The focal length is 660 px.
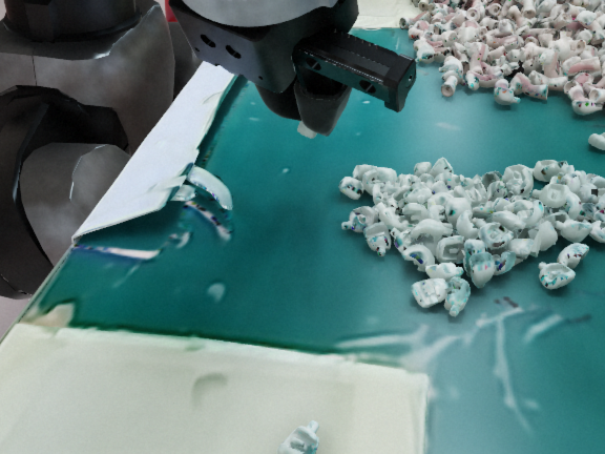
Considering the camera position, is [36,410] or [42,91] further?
[42,91]

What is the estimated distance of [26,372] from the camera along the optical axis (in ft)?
0.750

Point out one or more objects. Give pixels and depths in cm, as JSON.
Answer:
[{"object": "white strip", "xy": [178, 130], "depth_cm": 35.2}, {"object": "small white hollow shell", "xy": [560, 273], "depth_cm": 25.5}]

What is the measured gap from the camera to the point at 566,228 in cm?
27.0

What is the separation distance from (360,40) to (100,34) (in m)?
0.308

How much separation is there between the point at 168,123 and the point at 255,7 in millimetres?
188

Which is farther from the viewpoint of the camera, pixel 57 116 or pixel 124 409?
pixel 57 116

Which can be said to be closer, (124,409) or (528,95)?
(124,409)

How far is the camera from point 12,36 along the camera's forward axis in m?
0.458

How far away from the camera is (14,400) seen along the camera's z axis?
0.219m

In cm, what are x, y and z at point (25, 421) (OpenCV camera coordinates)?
(-8.7, 6.1, 21.2)

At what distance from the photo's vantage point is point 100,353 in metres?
0.235

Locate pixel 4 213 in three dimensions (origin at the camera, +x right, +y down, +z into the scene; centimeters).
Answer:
(-18.0, -0.8, 40.9)

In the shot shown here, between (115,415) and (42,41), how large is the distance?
32.4 cm

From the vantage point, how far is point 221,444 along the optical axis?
20.2 cm

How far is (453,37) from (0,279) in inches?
13.18

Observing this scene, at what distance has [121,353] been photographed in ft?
0.769

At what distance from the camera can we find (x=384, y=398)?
0.214 metres
